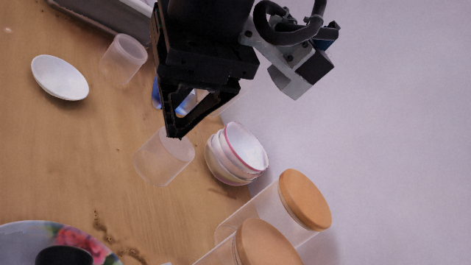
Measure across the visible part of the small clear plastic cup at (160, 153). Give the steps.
Physical span ≈ 6.8 cm
Opposite edges: (147, 140), (179, 172)
Span in the image = √((179 - 147)² + (172 - 140)²) = 45 px
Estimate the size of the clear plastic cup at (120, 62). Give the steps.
Physical span ≈ 9.1 cm
Opposite edges: (109, 80), (136, 39)
Span in the image = √((136 - 109)² + (80 - 39)²) = 49 px
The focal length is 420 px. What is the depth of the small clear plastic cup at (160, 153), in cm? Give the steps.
Depth = focal length × physical span / span in the image = 420 × 6.8 / 45 = 63.5 cm
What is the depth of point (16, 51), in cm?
60.8
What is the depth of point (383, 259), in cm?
60.8
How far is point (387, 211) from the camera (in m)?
0.626
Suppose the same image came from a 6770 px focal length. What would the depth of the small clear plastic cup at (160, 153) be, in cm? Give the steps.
Depth = focal length × physical span / span in the image = 6770 × 6.8 / 45 = 1023.0 cm
